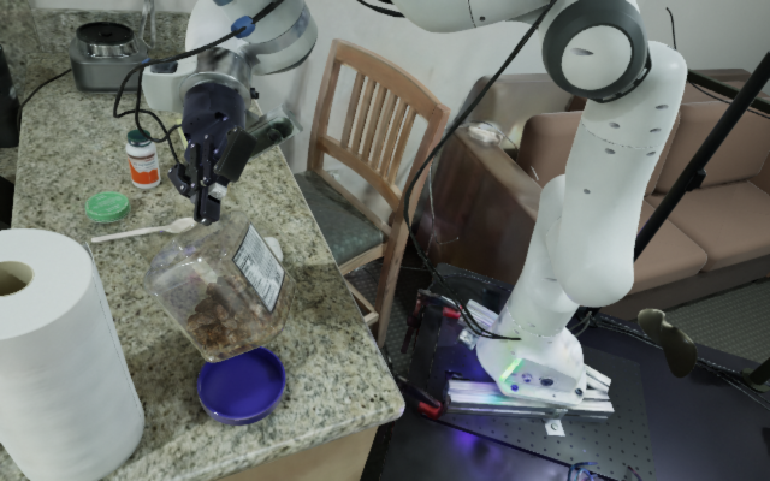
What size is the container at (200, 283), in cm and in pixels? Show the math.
Actual size ≈ 20.6 cm
Edge pixels: (169, 214), (261, 346)
Size in the image = √((261 - 169)² + (346 - 214)²) = 161 px
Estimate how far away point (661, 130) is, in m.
0.62
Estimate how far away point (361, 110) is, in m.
1.54
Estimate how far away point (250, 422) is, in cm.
65.9
